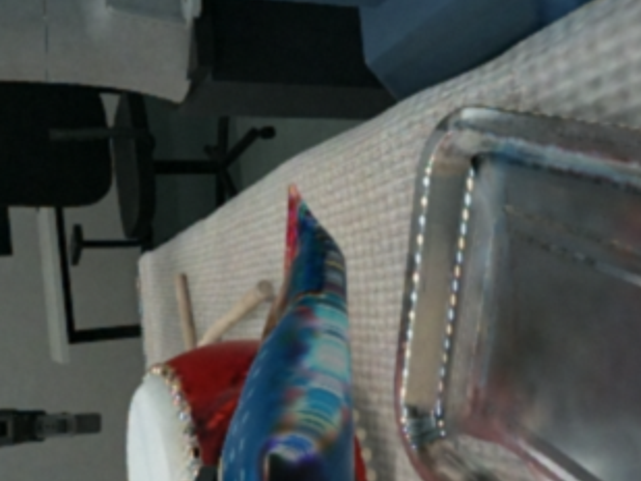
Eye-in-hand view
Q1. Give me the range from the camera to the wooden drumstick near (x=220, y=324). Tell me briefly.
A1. Approximately 687 mm.

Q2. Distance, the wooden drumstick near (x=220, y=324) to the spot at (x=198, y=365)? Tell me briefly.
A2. About 237 mm apart.

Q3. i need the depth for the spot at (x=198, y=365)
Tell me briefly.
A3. Around 452 mm.

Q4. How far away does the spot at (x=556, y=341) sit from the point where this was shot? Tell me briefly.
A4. About 289 mm from the camera.

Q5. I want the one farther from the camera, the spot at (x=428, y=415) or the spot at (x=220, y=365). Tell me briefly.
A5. That's the spot at (x=220, y=365).

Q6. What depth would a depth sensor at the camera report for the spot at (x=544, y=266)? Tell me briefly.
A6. Roughly 295 mm.

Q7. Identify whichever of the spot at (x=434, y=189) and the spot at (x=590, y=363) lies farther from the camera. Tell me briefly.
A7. The spot at (x=434, y=189) sits farther back.

